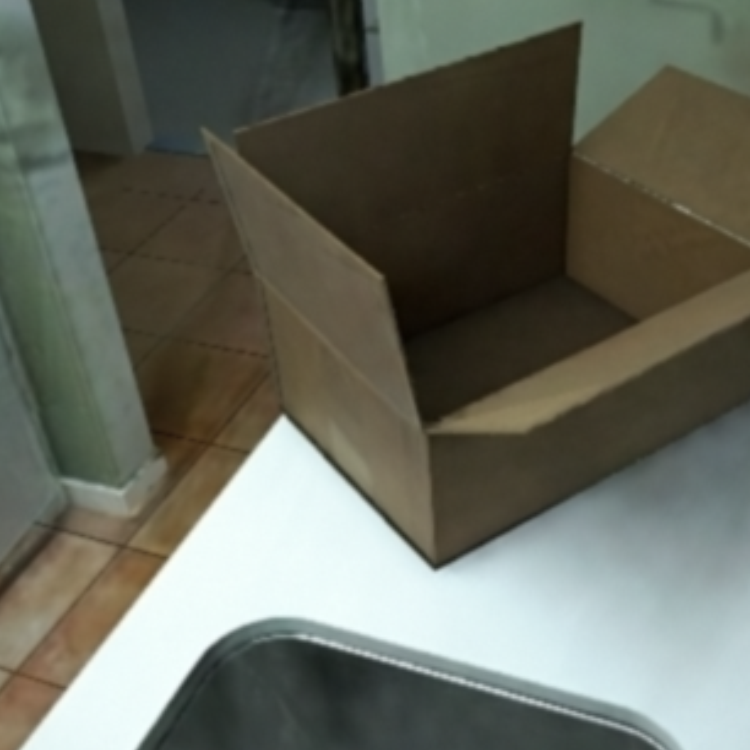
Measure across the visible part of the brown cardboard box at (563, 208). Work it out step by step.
True size ≈ 44.4 cm
Edge pixels: (516, 42), (636, 462)
Apparent size = √((636 − 516)² + (462 − 42)²) = 437 px
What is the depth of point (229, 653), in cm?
99.5
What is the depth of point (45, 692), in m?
2.09
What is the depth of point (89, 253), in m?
2.19
